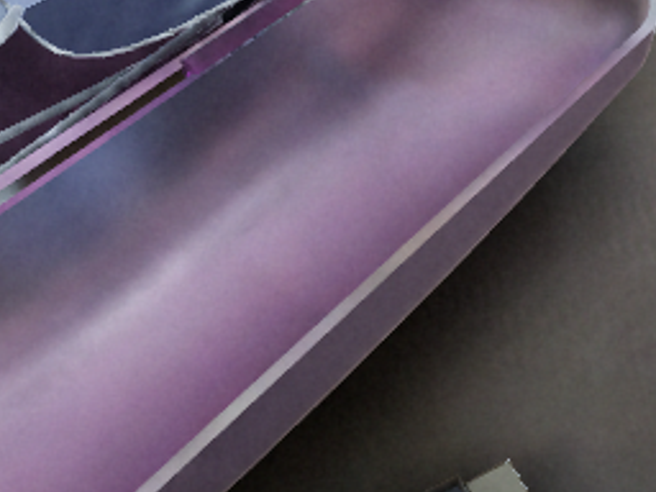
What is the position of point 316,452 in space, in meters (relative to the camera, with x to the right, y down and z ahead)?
(-0.001, 0.026, 0.130)

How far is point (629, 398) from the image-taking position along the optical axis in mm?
131

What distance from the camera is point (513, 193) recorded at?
118 mm

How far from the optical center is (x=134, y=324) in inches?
5.01

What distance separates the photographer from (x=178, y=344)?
123 millimetres

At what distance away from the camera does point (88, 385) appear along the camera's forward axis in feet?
0.397

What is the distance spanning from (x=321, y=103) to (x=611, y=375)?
0.057m

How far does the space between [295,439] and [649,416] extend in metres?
0.047

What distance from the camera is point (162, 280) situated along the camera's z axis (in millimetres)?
132

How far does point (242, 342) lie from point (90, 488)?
24 millimetres

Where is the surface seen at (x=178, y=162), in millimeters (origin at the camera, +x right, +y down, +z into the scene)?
(-21, -12, 139)

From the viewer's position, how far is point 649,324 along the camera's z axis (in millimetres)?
137

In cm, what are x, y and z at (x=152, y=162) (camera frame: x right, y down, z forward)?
(-2.4, -1.2, 13.7)

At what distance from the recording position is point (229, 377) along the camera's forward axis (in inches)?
4.64

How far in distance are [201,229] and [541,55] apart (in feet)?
0.181

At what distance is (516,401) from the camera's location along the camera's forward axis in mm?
132
